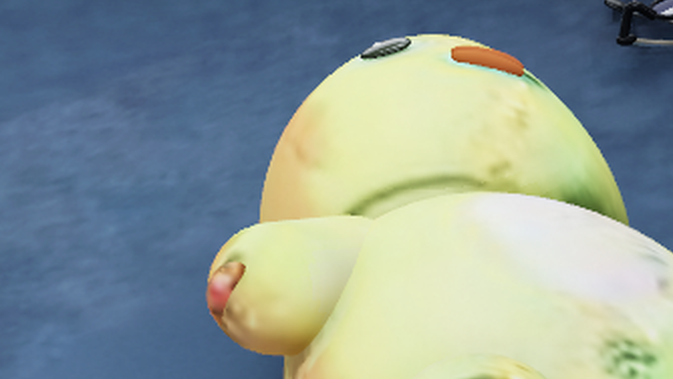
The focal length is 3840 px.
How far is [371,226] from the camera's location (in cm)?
96.6

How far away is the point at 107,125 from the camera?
116.8cm

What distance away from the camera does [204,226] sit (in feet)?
3.681

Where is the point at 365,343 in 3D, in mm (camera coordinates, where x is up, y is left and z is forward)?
(-37, -7, 919)

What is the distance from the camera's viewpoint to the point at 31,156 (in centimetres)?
115.6

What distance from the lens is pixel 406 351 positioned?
911mm

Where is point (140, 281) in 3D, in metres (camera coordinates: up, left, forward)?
(-0.026, 0.056, 1.101)

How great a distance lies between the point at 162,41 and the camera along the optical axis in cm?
120.6

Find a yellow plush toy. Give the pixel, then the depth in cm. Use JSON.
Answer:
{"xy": [480, 319], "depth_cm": 91.0}

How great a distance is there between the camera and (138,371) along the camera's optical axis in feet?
3.498

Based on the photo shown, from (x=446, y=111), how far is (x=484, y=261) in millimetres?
75

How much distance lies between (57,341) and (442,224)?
174 mm

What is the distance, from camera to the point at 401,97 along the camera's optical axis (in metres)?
0.996
